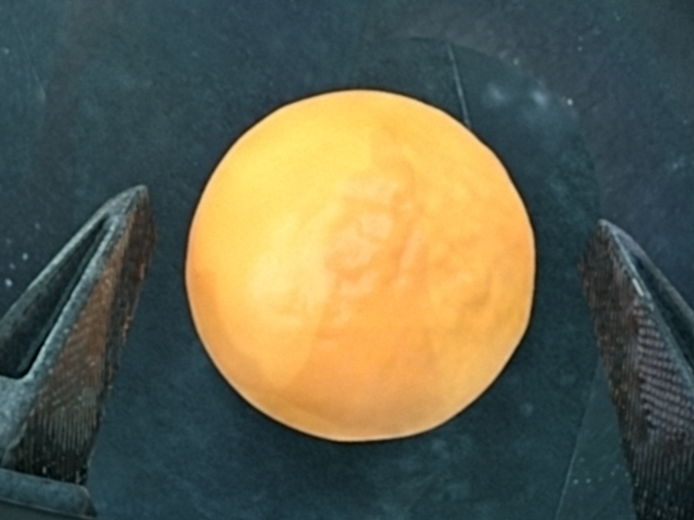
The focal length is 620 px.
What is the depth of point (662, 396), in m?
0.084
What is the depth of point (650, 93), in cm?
15.8
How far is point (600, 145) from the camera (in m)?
0.160
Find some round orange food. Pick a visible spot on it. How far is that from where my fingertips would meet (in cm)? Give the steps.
Where the fingertips would meet: at (376, 233), depth ≈ 12.2 cm
Round orange food: at (357, 299), depth ≈ 9.1 cm
Forward = object depth - fingertip depth = 9.1 - 12.2 = -3.1 cm
Right of the fingertips ≈ -0.6 cm
Down from the fingertips ≈ 0.8 cm
Total distance = √(forward² + right² + down²) = √((-3.1)² + (-0.6)² + 0.8²) = 3.3 cm
